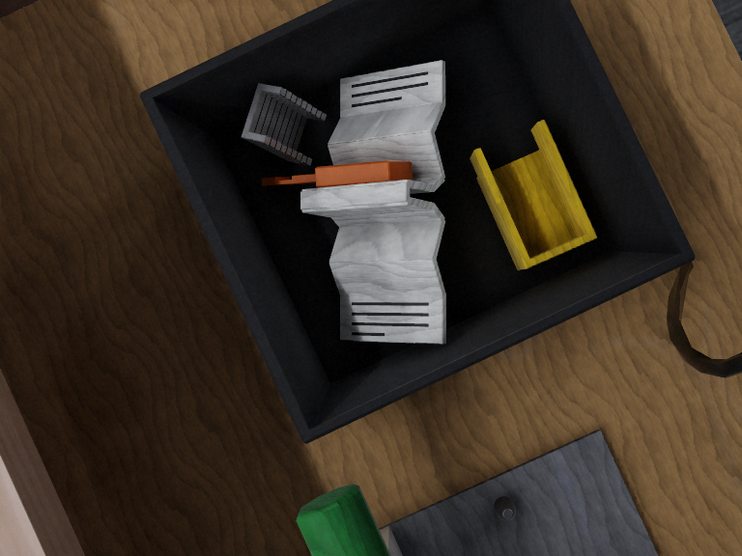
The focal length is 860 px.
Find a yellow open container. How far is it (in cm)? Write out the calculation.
Pixel: (556, 226)
Opposite edges: (491, 213), (570, 178)
Size in the image = sqrt((570 - 491)**2 + (213 - 178)**2) = 86 px
Physical size ~ 3.4 cm
Distance = focal length * physical size / size in the image = 860 * 3.4 / 86 = 34.0 cm
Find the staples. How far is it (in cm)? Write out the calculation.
Pixel: (284, 132)
Opposite edges: (274, 154), (293, 94)
Size in the image = sqrt((293 - 274)**2 + (154 - 94)**2) = 63 px
Physical size ~ 2.5 cm
Distance = focal length * physical size / size in the image = 860 * 2.5 / 63 = 34.1 cm
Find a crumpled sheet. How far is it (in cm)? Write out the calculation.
Pixel: (404, 293)
Opposite edges: (372, 72), (373, 341)
Size in the image = sqrt((373 - 372)**2 + (341 - 72)**2) = 269 px
Physical size ~ 10.7 cm
Distance = focal length * physical size / size in the image = 860 * 10.7 / 269 = 34.2 cm
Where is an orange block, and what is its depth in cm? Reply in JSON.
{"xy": [375, 172], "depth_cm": 31.2}
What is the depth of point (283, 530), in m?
0.356
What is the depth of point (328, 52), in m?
0.327
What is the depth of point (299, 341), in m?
0.335
